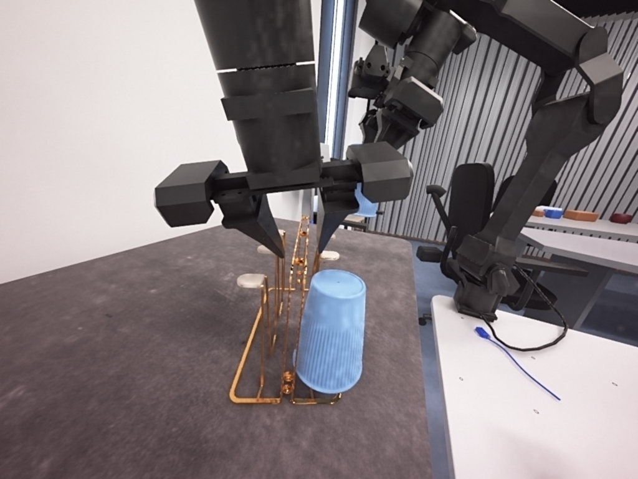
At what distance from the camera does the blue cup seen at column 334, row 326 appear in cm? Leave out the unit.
19
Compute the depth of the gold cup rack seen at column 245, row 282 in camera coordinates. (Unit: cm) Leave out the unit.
21
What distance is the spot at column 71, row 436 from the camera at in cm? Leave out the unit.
20
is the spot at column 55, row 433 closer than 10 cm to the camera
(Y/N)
N.
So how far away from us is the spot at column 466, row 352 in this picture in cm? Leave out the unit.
33
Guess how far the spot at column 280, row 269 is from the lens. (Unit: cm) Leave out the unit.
54
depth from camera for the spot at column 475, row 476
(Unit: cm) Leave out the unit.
19
